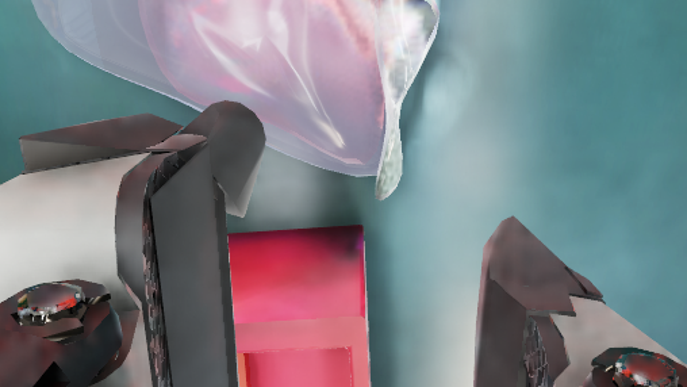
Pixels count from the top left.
Which side of the fingers is the twisted whitish wrapping at (399, 39) on, and how far over, in centimeters? Tell me briefly.
Answer: 0.9 cm right.
Which side of the fingers is the spot at (35, 38) on, and how far over, in centimeters? Tell me briefly.
Answer: 8.8 cm left.
Which side of the fingers is the spot at (421, 119) on, and how far over, in centimeters? Tell me briefly.
Answer: 1.7 cm right.
